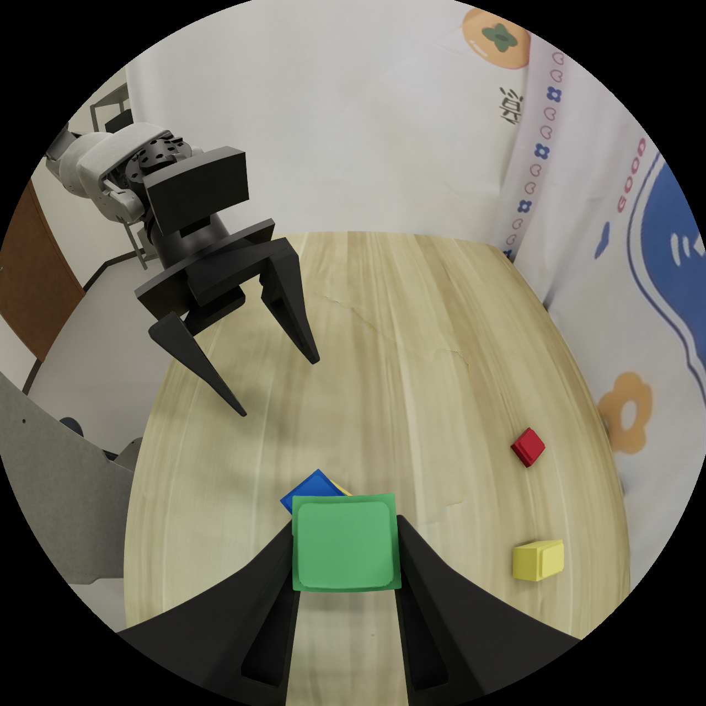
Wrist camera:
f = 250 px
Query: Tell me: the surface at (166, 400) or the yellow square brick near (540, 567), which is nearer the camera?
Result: The yellow square brick near (540, 567)
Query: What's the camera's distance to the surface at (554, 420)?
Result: About 0.234 m
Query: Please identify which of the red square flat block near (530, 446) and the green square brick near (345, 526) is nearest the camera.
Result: The green square brick
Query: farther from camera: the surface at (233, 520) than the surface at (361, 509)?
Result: Yes
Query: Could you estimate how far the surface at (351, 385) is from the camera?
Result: About 0.267 m
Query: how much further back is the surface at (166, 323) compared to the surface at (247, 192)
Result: About 0.021 m
